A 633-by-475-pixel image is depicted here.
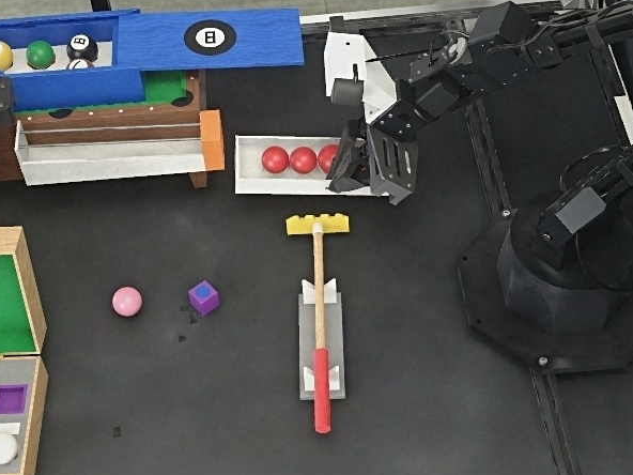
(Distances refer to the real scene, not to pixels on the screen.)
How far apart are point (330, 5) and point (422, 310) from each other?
1.520 meters

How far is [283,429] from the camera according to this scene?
45.92 inches

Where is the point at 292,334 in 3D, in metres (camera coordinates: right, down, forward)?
(-0.025, 0.099, 1.234)

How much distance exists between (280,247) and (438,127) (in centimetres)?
25.0

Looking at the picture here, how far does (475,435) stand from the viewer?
115.5 centimetres

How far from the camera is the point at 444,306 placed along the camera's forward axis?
49.16 inches

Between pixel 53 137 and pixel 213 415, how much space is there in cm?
34.2

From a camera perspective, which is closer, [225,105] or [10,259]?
[10,259]

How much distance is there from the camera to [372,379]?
47.15 inches

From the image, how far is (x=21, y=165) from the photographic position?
123.9 cm

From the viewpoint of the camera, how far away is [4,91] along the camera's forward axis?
45.52 inches

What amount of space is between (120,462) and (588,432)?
1.471 feet

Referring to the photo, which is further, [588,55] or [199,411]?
[588,55]

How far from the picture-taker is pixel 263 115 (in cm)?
142.6

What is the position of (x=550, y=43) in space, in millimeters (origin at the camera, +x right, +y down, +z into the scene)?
(196, -163, 1012)

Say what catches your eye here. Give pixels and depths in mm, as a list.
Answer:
- flat lid (137, 46): 1264 mm
- green ball (35, 54): 1286 mm
- chalk (204, 293): 1241 mm
- red ball (302, 163): 1271 mm
- white ball (0, 443): 1100 mm

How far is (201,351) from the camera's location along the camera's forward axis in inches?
48.22

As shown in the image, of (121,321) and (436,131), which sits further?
(436,131)
